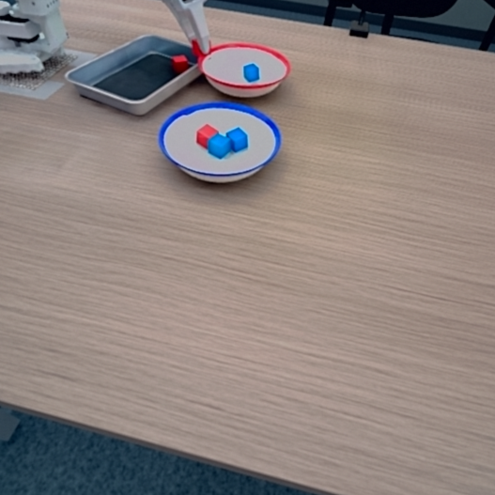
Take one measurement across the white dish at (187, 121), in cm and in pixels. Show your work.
Physical size: about 13.8 cm
Edges: (158, 142), (280, 142)
Size in pixels = 280 - 158 = 122 px
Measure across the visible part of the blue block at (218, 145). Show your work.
Physical size: about 3.1 cm
Edges: (207, 140), (230, 151)
Size in pixels = sqrt((230 - 207)^2 + (151 - 140)^2) = 25 px
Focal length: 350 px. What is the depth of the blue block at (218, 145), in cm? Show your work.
Distance = focal length * physical size / size in pixels = 350 * 3.1 / 25 = 43.4 cm
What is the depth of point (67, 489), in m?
0.78
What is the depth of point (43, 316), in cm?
28.4
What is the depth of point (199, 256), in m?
0.33
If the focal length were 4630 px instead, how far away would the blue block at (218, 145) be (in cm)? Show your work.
Distance = focal length * physical size / size in pixels = 4630 * 3.1 / 25 = 574.1 cm
